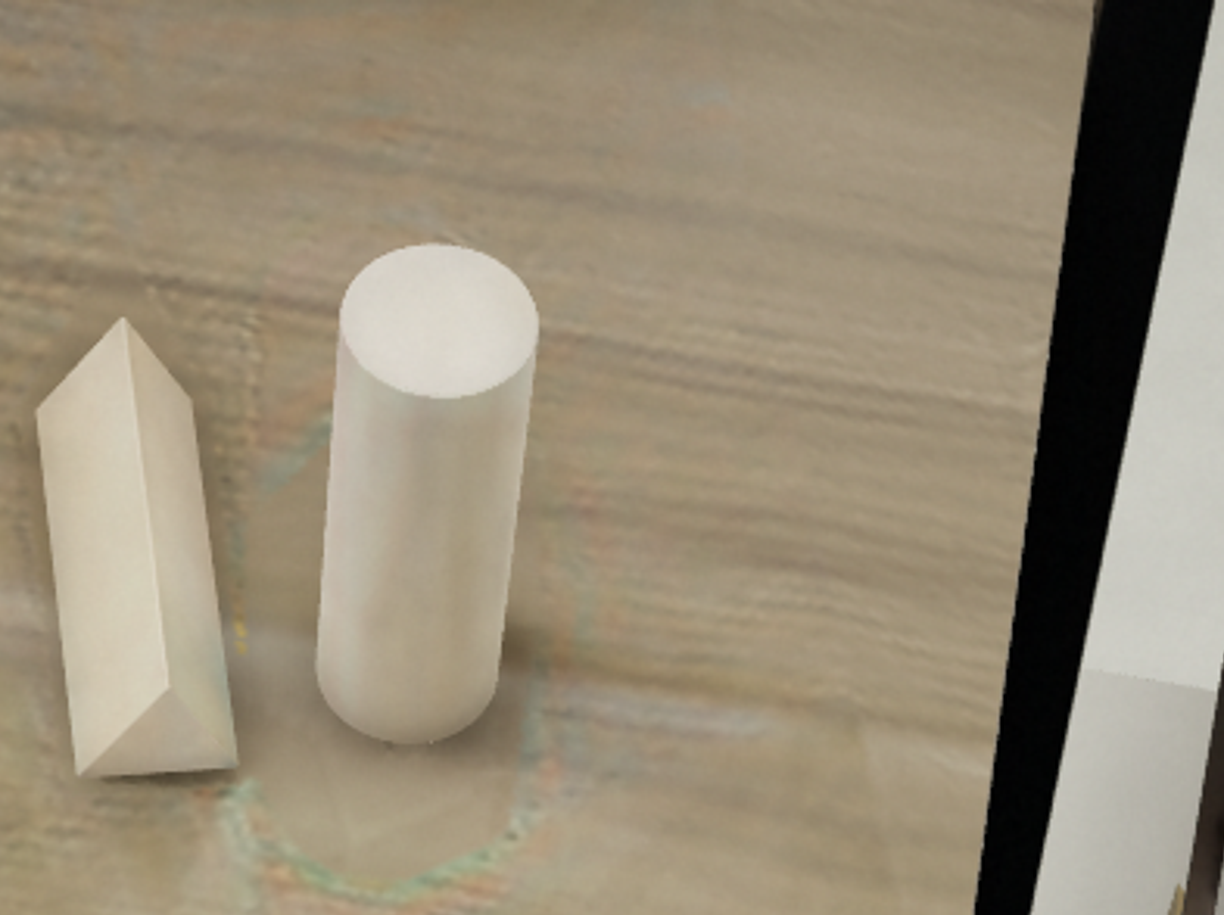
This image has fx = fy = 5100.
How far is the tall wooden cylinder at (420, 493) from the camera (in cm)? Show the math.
True size ≈ 2.9 cm
Endpoints: (327, 487), (516, 501)
Apparent size = √((516 − 327)² + (501 − 487)²) = 190 px
Depth = focal length × true size ÷ apparent size = 5100 × 2.9 ÷ 190 = 77.8 cm
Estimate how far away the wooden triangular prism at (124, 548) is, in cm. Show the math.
True size ≈ 2.5 cm
Endpoints: (53, 557), (208, 539)
Apparent size = √((208 − 53)² + (557 − 539)²) = 156 px
Depth = focal length × true size ÷ apparent size = 5100 × 2.5 ÷ 156 = 81.7 cm
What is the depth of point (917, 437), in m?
0.859
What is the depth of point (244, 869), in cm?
80.1
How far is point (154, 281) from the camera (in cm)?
86.6
